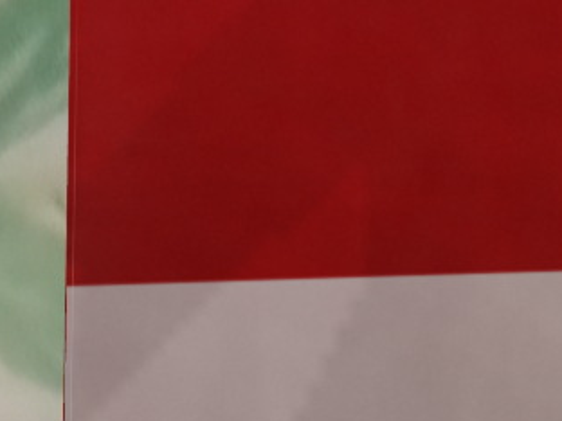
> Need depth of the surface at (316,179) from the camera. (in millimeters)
87
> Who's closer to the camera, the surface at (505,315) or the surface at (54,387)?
surface at (505,315)
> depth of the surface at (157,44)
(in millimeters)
88
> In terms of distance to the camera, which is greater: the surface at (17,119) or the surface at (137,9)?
surface at (17,119)
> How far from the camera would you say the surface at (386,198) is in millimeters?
86
